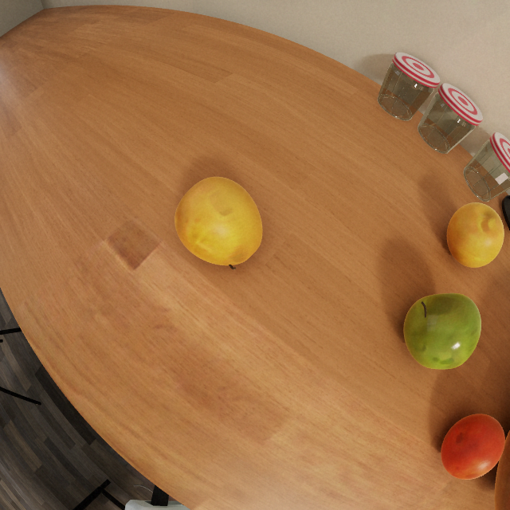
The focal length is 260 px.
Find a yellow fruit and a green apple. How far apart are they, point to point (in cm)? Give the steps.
Yellow fruit: at (209, 225), depth ≈ 19.8 cm
Green apple: at (448, 334), depth ≈ 17.4 cm
Gap in the image plane ≈ 22.1 cm
Depth gap = 19.8 - 17.4 = 2.4 cm
Total distance = sqrt(gap in the image plane^2 + depth gap^2) = sqrt(22.1^2 + 2.4^2) = 22.2 cm
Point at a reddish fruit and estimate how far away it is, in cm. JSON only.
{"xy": [477, 439], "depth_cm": 14.7}
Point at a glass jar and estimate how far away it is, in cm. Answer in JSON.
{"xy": [403, 94], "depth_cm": 32.1}
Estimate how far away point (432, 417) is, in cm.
21.4
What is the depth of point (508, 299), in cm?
27.2
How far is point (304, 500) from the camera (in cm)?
17.9
